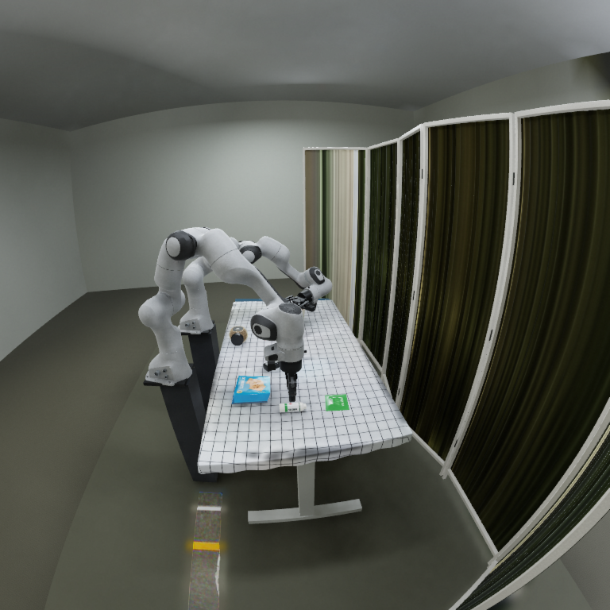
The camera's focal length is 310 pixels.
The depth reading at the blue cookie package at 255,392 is 114 centimetres.
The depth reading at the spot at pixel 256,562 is 106 centimetres.
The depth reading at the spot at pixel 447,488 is 141 centimetres.
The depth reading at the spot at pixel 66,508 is 112 centimetres.
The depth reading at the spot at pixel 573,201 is 67 centimetres.
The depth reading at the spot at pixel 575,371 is 71 centimetres.
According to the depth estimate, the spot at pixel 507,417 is 103 centimetres from the camera.
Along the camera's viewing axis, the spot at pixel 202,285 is 162 centimetres out.
